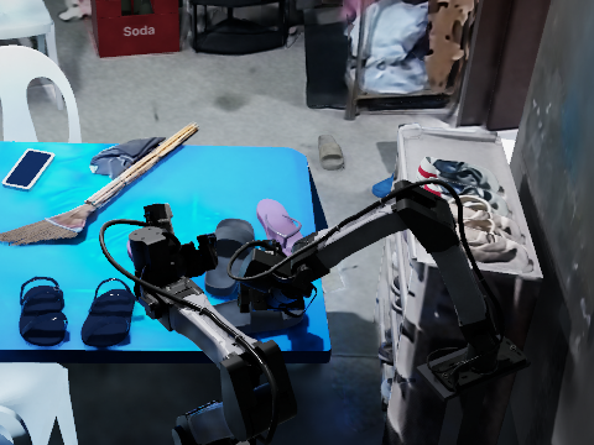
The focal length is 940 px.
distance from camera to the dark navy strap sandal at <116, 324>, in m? Around 1.97 m.
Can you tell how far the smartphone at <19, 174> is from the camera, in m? Around 2.40 m.
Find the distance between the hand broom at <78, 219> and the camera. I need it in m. Around 2.23 m.
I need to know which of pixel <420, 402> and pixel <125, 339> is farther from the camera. Pixel <420, 402>.
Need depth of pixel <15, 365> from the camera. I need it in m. Around 2.36 m.
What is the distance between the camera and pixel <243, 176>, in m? Around 2.48 m.
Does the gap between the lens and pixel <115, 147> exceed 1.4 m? Yes.
